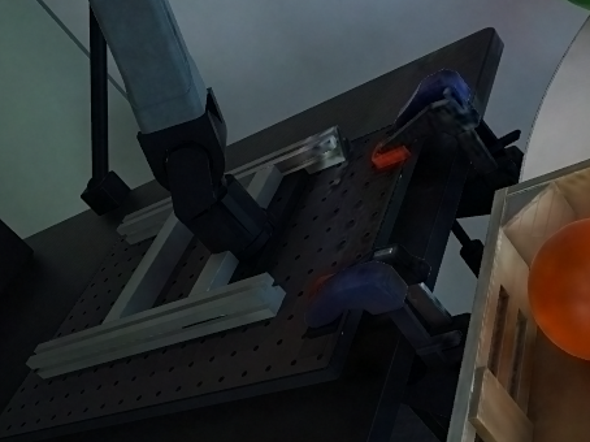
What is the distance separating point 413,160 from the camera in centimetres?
75.9

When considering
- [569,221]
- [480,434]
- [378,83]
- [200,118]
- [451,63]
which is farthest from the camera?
[378,83]

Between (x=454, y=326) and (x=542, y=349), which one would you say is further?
(x=454, y=326)

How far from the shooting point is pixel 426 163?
0.749 metres

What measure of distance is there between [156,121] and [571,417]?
419 mm

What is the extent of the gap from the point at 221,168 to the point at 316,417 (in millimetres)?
241

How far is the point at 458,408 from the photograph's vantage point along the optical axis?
0.398m

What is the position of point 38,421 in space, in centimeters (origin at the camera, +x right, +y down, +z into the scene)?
(-24.6, 19.2, 83.4)

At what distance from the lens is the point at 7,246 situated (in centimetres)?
128.9

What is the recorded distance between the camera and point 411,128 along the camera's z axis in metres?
0.729

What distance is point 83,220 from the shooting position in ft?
4.207

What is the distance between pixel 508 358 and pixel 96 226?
872 mm

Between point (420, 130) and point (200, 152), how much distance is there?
0.611 feet

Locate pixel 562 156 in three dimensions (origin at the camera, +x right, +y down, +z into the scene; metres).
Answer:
(0.187, -0.045, 0.594)

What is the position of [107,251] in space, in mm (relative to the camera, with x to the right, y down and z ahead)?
(-240, 39, 1112)

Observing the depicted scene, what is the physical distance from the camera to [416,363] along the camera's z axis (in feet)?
2.074

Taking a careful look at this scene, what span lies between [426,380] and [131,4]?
361 millimetres

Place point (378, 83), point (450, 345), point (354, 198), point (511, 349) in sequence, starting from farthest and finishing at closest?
point (378, 83) > point (354, 198) > point (450, 345) > point (511, 349)

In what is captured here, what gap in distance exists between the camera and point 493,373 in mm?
428

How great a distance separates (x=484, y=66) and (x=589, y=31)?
0.445 feet

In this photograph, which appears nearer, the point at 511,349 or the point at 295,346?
the point at 511,349

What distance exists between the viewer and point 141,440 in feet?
2.328

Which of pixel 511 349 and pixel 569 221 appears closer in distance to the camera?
pixel 511 349
